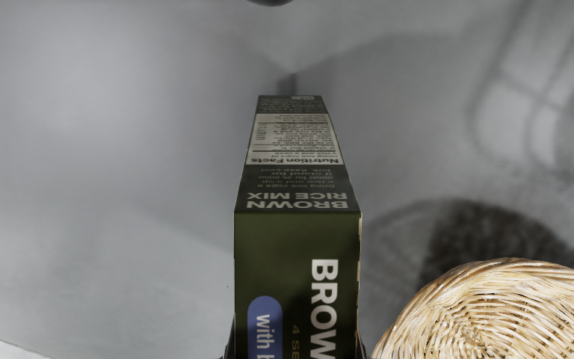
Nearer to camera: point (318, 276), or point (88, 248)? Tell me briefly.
Looks like point (318, 276).
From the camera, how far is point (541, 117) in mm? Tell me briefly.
Roughly 360 millimetres from the viewpoint.
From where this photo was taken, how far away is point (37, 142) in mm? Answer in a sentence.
Its depth is about 364 millimetres.
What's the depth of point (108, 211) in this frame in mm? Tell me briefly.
375 millimetres or so.
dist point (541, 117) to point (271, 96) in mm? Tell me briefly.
Somewhere around 146 millimetres.
